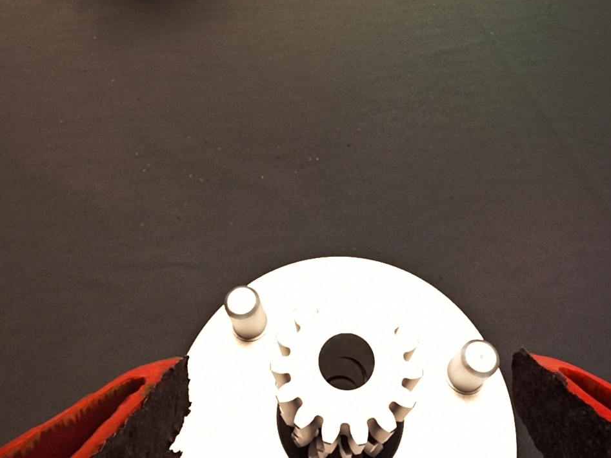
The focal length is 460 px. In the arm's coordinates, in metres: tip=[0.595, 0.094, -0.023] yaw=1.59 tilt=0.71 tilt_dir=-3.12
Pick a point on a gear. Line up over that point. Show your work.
Gear: pixel (328, 329)
Going straight down, the gripper lands at: (344, 438)
Gap right in the image ≈ -0.005 m
Gap up in the image ≈ 0.025 m
Image right, in the arm's axes = (cos(yaw), sin(yaw)) = (cos(1.59), sin(1.59)) = (-0.019, 1.000)
Image up, in the arm's axes = (-sin(yaw), cos(yaw)) = (-1.000, -0.019)
Move = gap right × image right + gap up × image up = -0.005 × (-0.019, 1.000) + 0.025 × (-1.000, -0.019) = (-0.025, -0.005) m
Goal = tip + move = (0.595, 0.094) + (-0.025, -0.005) = (0.570, 0.089) m
Length of the move = √((-0.025)² + (-0.005)²) = 0.025 m
Lined up already (within 0.02 m)? 0.025 ≥ 0.02, so no
